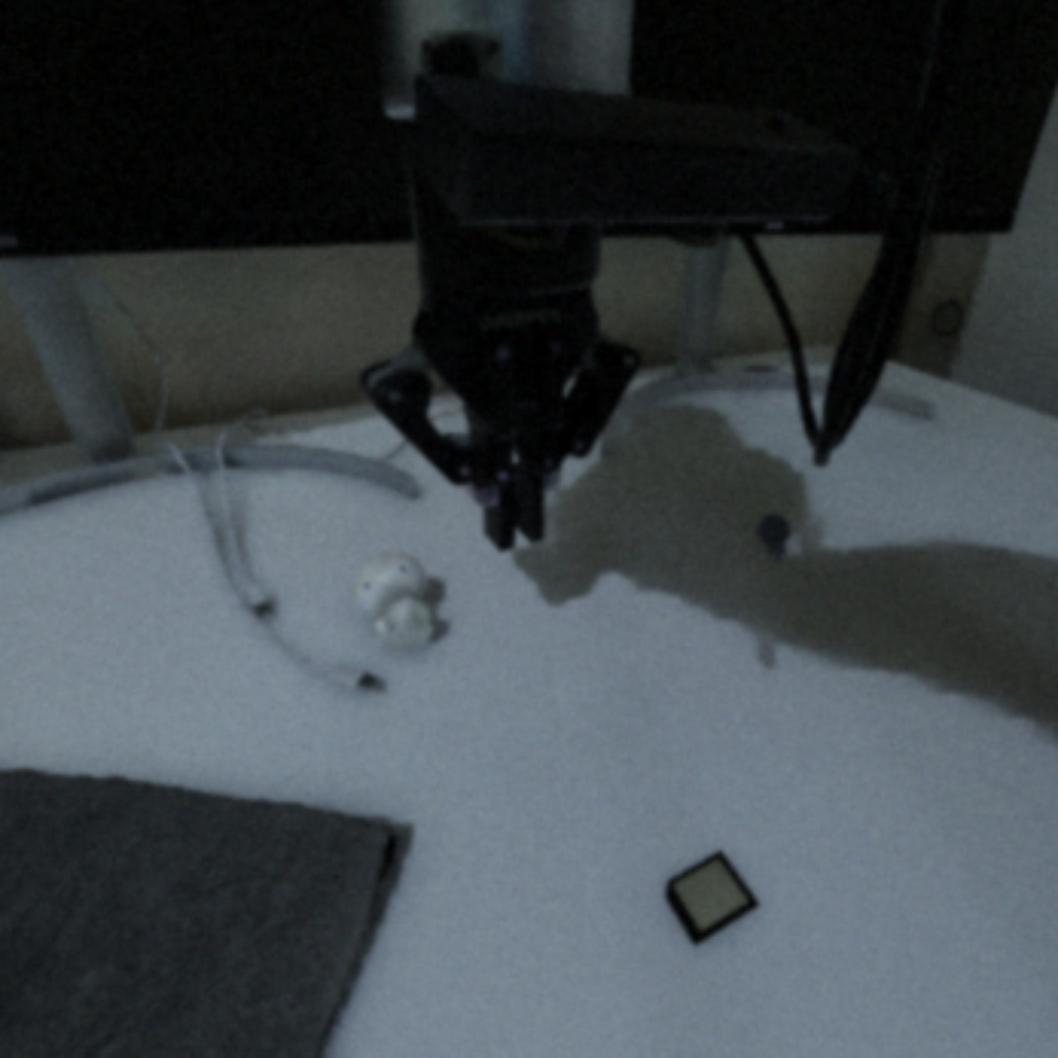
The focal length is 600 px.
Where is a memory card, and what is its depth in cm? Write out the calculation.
Pixel: (702, 910)
Opposite edges: (677, 916), (740, 876)
Size in pixels = sqrt((740 - 677)^2 + (916 - 876)^2) = 75 px
Physical size ≈ 3.2 cm
Distance = focal length * physical size / size in pixels = 600 * 3.2 / 75 = 25.6 cm
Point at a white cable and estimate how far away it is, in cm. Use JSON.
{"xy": [339, 675], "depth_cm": 32.4}
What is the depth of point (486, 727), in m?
0.313
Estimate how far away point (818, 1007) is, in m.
0.215
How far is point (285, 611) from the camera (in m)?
0.384
